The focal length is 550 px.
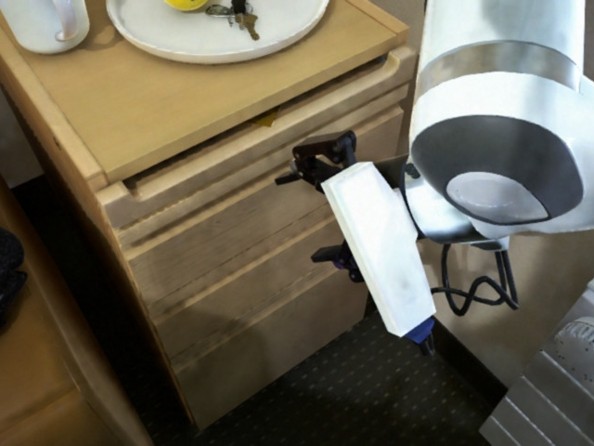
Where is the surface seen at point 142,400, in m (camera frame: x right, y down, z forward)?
(-0.308, 0.354, 1.096)

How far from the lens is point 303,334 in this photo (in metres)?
0.98

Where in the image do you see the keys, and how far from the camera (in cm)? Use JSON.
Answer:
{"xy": [250, 19], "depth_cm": 63.1}

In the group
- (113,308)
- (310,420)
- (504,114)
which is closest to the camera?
(504,114)

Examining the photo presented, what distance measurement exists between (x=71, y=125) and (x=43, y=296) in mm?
169

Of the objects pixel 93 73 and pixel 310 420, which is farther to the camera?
pixel 310 420

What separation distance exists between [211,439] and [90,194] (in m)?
0.70

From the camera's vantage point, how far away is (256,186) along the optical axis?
62.3 centimetres

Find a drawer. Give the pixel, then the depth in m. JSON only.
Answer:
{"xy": [186, 322], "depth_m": 0.711}

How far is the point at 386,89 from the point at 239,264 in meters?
0.28

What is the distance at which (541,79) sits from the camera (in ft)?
0.97

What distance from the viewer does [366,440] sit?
3.441ft

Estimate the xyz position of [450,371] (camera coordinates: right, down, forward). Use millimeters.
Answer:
(310, 299, 1131)

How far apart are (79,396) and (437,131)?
32.3cm

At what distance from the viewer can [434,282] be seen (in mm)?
1029

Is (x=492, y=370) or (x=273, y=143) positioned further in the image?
(x=492, y=370)

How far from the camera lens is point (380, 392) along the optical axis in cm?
110.7

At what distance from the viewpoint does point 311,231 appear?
2.499 ft

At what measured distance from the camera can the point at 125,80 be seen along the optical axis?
578 mm
